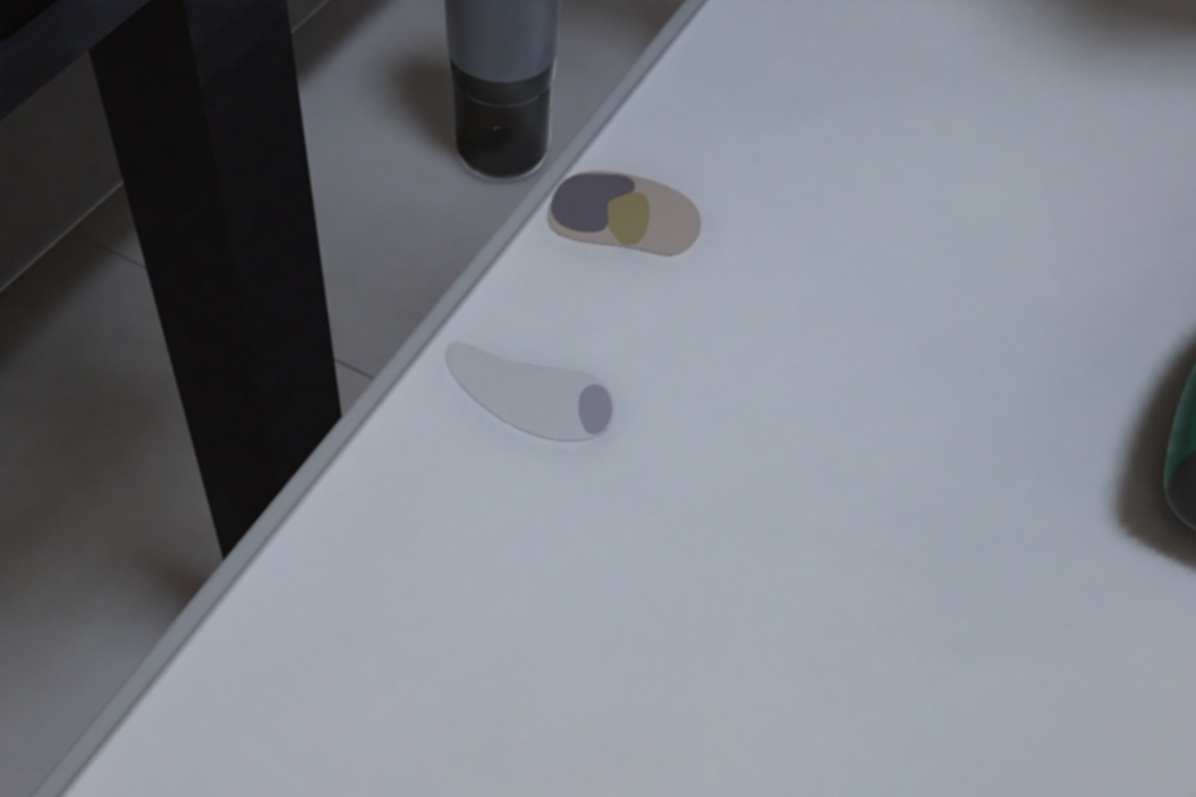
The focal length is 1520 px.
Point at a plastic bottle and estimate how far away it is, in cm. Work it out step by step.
Pixel: (505, 34)
Endpoints: (452, 88), (552, 88)
Apparent size = 552 − 452 = 100 px
Physical size ≈ 6.1 cm
Distance from the camera = focal length × physical size ÷ apparent size = 1520 × 6.1 ÷ 100 = 92.7 cm
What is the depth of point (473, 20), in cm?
87.7
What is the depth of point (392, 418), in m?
0.31
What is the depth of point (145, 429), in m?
0.86
